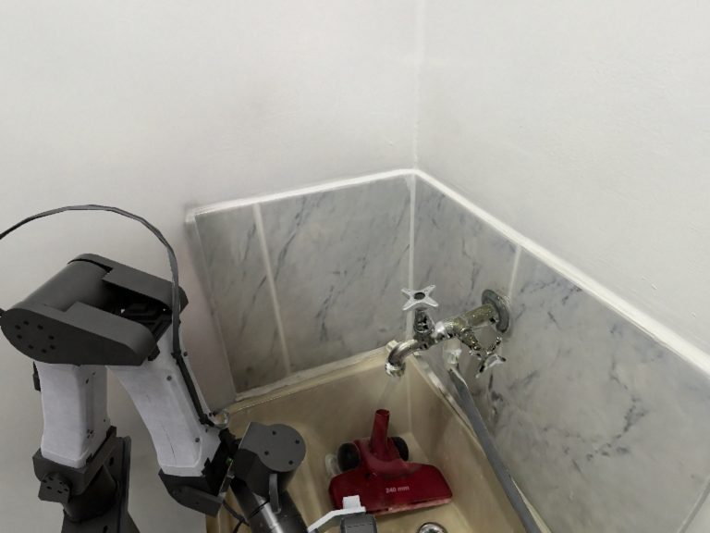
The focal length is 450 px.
Report the depth value at the grey hose at 509,491. (in cm) Just the number.
=> 56.4
Camera-to-point 316,397 range (cm)? Just the number.
=> 83.4
What depth would a depth sensor at the camera report for point 89,443 (cm)? Just the number.
=> 52.5
Estimate how far from the lens the metal wall tap at 432,336 is. (in cm) Just the number.
=> 52.7
Is it more than 100 cm from the camera to the tap handle at 423,299?
=> no
Could you estimate how far the metal valve handle at 487,356 is from the camera (cm)? Just the number.
=> 48.7
